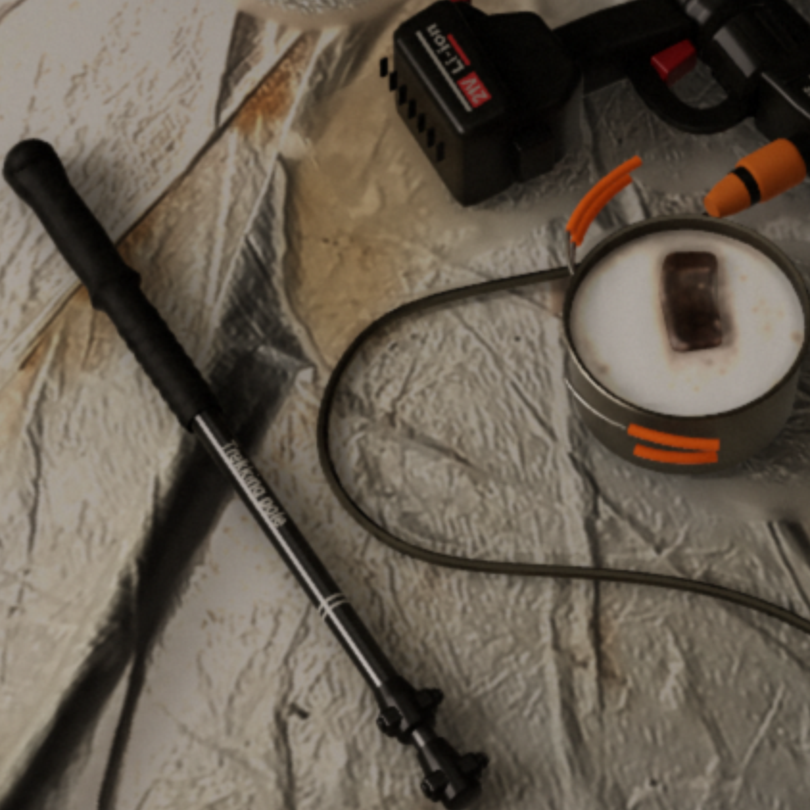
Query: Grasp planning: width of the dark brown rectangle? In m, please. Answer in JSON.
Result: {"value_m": 0.03}
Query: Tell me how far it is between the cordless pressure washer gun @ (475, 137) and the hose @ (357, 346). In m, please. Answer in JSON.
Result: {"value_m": 0.13}
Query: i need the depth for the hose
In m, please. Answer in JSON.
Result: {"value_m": 2.31}
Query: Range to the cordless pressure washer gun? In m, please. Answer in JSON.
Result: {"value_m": 2.30}
